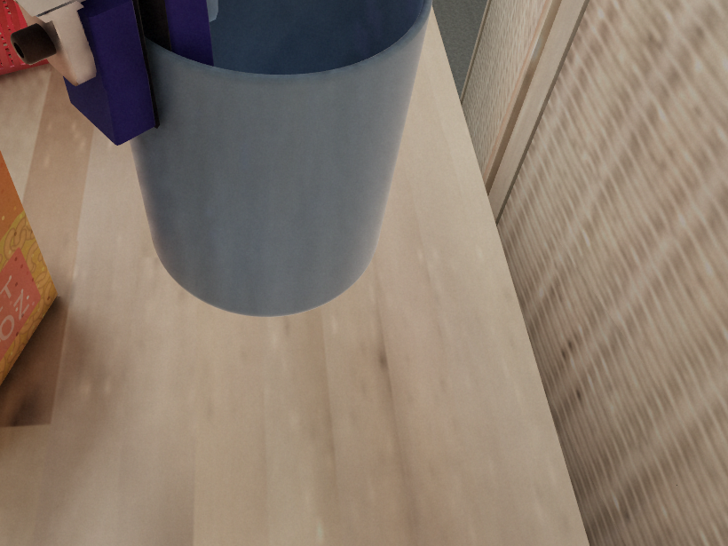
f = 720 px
- Need depth of the surface at (27,40) from the camera. I need it in centimeters. A rough figure will do. Don't use digits.
- fourteen centimetres
- How far back from the lens is the surface at (375,50) (centimeters)? A rough figure will do. Don't use digits.
- twenty-two centimetres
- distance from camera to the surface at (279,127) (centimeters)? A rough figure will do. Don't use digits.
- sixteen centimetres
- Please tell me whether the surface at (148,205) or the surface at (450,61) is farther from the camera.
- the surface at (450,61)
- Estimate how far from the lens the surface at (178,150) is. I need it in centimeters. A rough figure will do. Don't use digits.
- seventeen centimetres
- Taking depth into account, what's the distance between the surface at (279,127) and the surface at (148,205) (centimeters)? A rough figure will do. Don't use digits.
- seven centimetres
